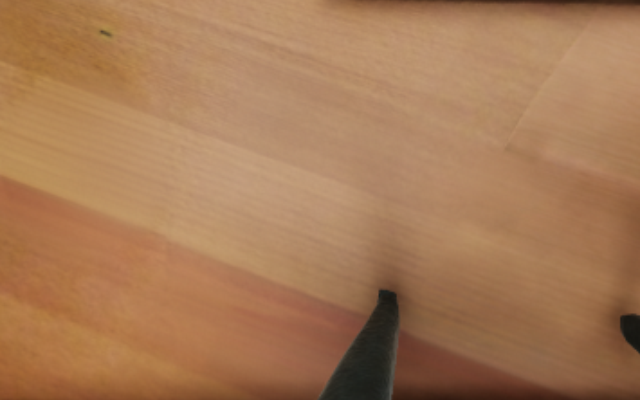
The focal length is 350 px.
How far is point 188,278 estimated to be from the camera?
16.4 cm

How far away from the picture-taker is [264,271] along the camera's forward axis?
0.505ft

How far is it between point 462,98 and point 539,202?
1.98 inches

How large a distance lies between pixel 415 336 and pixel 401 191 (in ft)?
0.181

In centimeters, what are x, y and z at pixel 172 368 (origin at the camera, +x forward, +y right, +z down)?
(17.0, -5.0, 6.2)

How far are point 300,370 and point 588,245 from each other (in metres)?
0.121

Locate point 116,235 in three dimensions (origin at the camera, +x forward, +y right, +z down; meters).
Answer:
(0.171, -0.075, 0.010)

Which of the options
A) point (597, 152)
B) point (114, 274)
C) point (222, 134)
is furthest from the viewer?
point (114, 274)

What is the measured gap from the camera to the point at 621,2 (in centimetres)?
9.8

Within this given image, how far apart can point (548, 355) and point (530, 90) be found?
0.331 feet

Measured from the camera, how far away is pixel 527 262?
0.401 feet

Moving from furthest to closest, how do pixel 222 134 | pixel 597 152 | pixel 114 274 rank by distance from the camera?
pixel 114 274 > pixel 222 134 > pixel 597 152

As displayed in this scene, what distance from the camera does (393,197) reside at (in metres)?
0.135

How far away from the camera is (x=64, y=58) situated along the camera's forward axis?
16.9 cm

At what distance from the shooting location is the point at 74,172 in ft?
0.568

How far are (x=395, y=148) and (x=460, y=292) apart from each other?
61mm

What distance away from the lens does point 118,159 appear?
16.7 cm

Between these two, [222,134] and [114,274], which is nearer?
[222,134]

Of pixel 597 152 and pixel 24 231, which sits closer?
pixel 597 152

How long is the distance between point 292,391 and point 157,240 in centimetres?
8.0

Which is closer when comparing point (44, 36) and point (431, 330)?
point (431, 330)

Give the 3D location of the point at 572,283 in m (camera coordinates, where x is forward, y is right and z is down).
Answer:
(0.118, 0.097, 0.032)

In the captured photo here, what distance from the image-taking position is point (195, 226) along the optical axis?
0.526 ft
